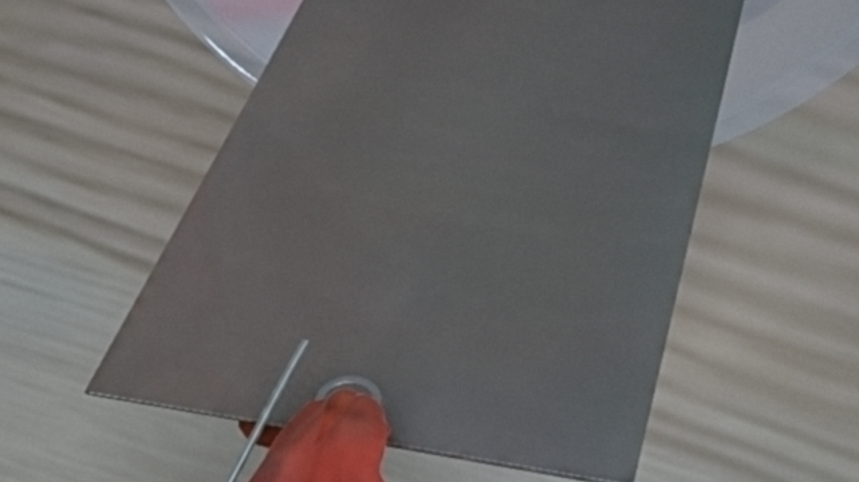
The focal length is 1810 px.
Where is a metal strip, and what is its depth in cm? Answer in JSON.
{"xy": [536, 165], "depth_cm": 16.1}
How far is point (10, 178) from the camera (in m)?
0.28
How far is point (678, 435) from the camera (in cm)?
25.7
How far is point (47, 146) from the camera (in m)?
0.28
